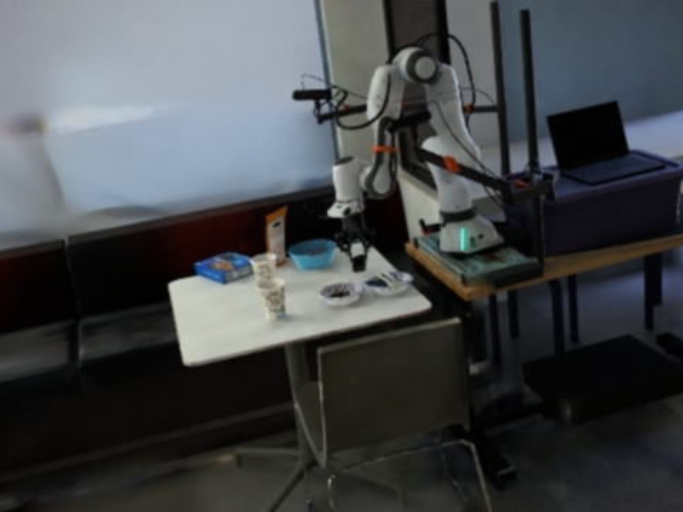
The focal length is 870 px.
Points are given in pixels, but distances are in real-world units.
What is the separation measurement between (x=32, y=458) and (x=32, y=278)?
28.95 inches

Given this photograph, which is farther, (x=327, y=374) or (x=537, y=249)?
(x=537, y=249)

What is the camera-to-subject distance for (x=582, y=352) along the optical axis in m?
3.53

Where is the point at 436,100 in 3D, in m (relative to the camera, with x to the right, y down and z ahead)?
(0.311, -0.512, 2.839)

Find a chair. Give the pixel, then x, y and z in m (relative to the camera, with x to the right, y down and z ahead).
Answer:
[347, 393], at (0.018, 0.380, 2.403)

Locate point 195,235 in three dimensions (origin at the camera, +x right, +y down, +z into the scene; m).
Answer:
(-0.623, -0.088, 3.752)

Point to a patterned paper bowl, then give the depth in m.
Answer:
[330,290], 2.844 m

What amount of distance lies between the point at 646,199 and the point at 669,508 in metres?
1.03

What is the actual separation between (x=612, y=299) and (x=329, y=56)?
6.090 ft

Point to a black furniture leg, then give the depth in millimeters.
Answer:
(650,290), 3876 millimeters

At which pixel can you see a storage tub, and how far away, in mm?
(646,209), 2973 mm

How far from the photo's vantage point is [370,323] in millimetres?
2608

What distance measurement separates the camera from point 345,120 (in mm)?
3973

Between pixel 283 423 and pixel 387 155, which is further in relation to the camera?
pixel 283 423

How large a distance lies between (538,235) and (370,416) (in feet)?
2.82

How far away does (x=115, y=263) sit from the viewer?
3689mm

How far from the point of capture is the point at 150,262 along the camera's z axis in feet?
12.21

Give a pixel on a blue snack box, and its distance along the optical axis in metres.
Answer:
(221,265), 3.173 metres

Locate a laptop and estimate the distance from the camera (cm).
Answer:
(596, 141), 315.8 cm

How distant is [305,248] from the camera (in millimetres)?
3226

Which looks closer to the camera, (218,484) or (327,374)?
(327,374)

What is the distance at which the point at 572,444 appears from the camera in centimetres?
317.0

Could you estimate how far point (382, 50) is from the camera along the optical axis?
3925 millimetres
